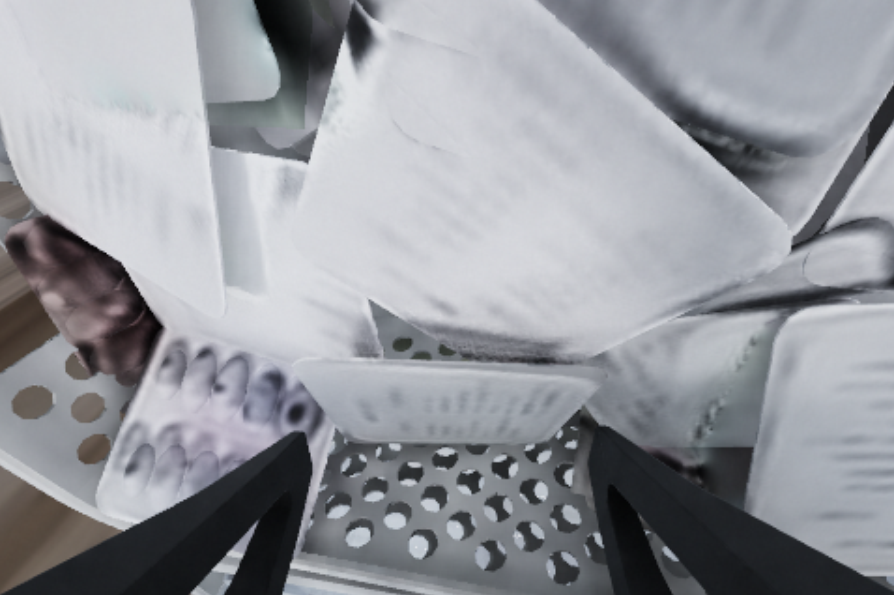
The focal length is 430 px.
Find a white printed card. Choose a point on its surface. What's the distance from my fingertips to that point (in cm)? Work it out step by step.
Where the fingertips would meet: pixel (450, 447), depth ~ 11.3 cm
White printed card: pixel (419, 388), depth ~ 9.4 cm
Forward = object depth - fingertip depth = 9.4 - 11.3 = -1.9 cm
Right of the fingertips ~ -0.6 cm
Down from the fingertips ~ -1.7 cm
Straight-line distance = sqrt(forward**2 + right**2 + down**2) = sqrt((-1.9)**2 + (-0.6)**2 + (-1.7)**2) = 2.6 cm
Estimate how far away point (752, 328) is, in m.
0.086
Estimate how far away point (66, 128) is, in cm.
8.5
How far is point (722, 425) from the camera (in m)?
0.115
